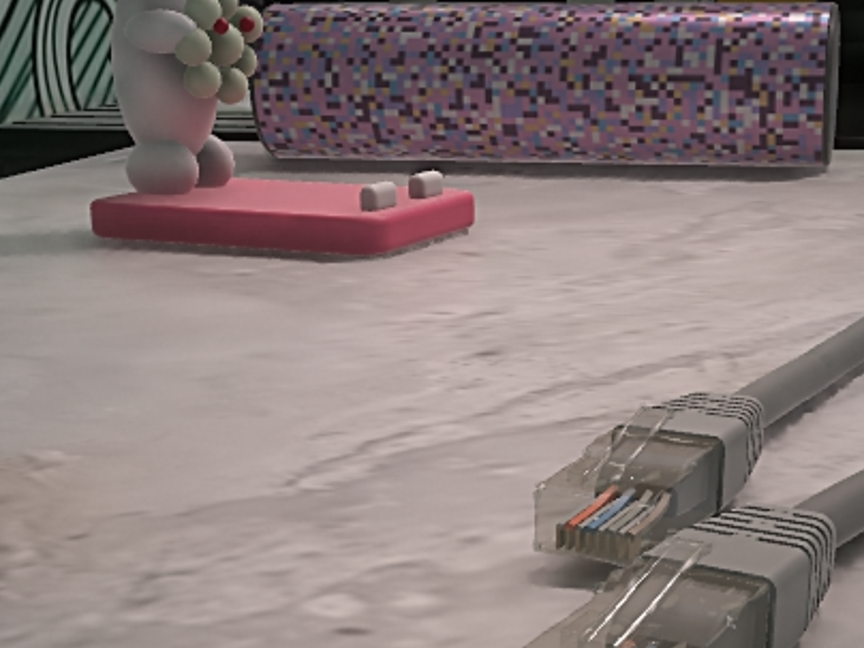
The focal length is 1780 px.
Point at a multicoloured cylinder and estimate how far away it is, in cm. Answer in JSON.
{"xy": [473, 95], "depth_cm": 49.7}
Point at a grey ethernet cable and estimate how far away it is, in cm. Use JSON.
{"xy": [698, 602], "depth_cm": 13.8}
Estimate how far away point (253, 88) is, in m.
0.510
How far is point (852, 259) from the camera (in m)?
0.350
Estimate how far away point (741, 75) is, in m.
0.480
